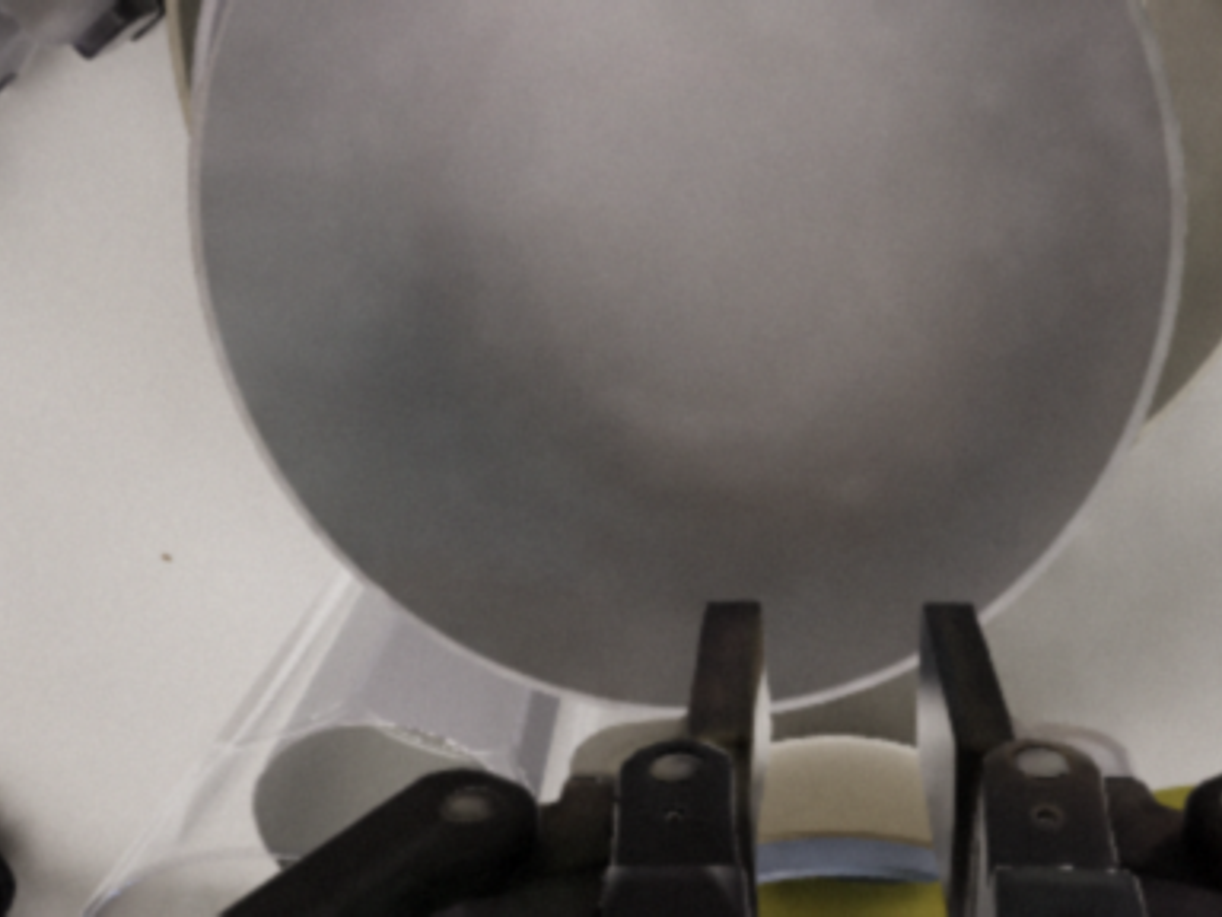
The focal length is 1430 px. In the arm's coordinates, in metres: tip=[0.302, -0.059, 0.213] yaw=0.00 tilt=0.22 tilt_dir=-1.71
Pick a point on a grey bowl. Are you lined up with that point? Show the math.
Grey bowl: at (208, 14)
Where the gripper would land: (847, 257)
Gap right in the picture ≈ -0.108 m
Gap up in the picture ≈ 0.059 m
Picture right, in the arm's axes = (cos(yaw), sin(yaw)) = (cos(0.00), sin(0.00)) = (1.000, 0.000)
Picture up, in the arm's axes = (-sin(yaw), cos(yaw)) = (0.000, 1.000)
Move = gap right × picture right + gap up × picture up = -0.108 × (1.000, 0.000) + 0.059 × (0.000, 1.000) = (-0.108, 0.059) m
Target = tip + move = (0.302, -0.059) + (-0.108, 0.059) = (0.194, 0.000) m
Distance to move = √((-0.108)² + 0.059²) = 0.123 m
Lined up (within 0.02 m)? 0.123 ≥ 0.02, so no
